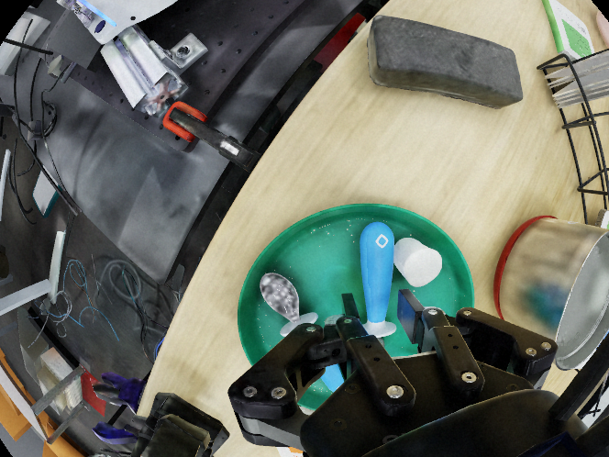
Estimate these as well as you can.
Seen from the camera, the black wire rack at [572, 125] lies at a depth of 5.0 inches.
The blue handled spoon at [273, 293] has a depth from the camera of 7.2 inches.
The distance from the black wire rack at [572, 125] to the blue handled spoon at [273, 293] is 12.5 inches.
The silver round container at [546, 254] appears at a camera distance of 4.8 inches.
